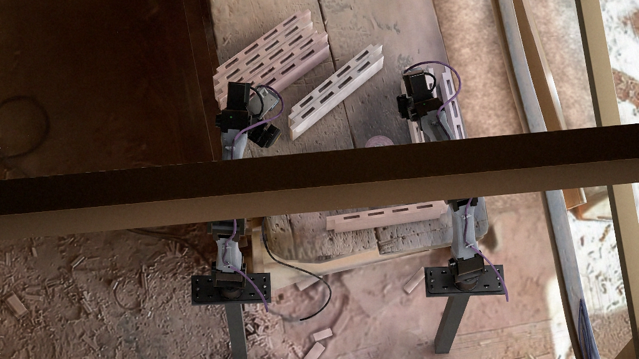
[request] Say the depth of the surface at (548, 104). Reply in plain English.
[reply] Close to 4.88 meters.
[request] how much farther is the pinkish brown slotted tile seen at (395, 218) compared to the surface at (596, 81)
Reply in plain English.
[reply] That's about 1.02 meters.
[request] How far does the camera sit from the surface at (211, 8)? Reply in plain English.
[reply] Maybe 4.56 meters.
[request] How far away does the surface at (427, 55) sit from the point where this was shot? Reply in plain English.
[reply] It's about 4.51 meters away.
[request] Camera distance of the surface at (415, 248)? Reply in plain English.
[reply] Roughly 4.32 meters.
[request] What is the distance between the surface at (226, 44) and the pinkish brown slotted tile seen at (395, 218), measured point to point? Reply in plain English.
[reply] About 0.71 meters.
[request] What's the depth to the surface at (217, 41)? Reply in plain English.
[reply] Estimated at 4.52 meters.
